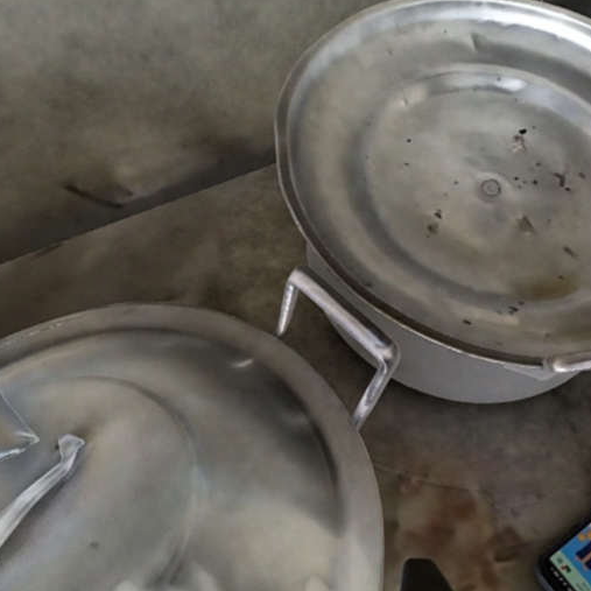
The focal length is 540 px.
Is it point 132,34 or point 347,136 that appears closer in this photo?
point 347,136

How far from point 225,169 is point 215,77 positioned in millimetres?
135

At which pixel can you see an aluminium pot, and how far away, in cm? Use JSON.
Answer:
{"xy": [364, 333], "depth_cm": 27.2}

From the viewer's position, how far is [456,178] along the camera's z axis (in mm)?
414

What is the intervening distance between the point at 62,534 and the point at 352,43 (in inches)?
15.04

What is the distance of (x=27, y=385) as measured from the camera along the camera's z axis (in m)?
0.28

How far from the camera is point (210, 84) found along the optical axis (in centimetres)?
67.0

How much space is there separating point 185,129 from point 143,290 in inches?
9.88

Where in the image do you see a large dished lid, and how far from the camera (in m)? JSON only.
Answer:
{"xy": [420, 155], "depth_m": 0.425}

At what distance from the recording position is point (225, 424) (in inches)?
10.07

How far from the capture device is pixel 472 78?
0.45m

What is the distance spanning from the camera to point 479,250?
0.39 meters

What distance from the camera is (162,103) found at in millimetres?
657

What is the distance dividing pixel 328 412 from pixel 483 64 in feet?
1.11

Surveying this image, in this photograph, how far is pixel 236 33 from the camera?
2.103 ft

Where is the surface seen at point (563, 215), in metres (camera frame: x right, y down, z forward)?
(0.207, -0.062, 0.398)

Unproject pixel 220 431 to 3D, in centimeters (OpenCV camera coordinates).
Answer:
(-3.2, 6.1, 25.2)

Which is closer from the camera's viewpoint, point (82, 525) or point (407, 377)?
point (82, 525)

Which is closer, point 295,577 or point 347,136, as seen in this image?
point 295,577
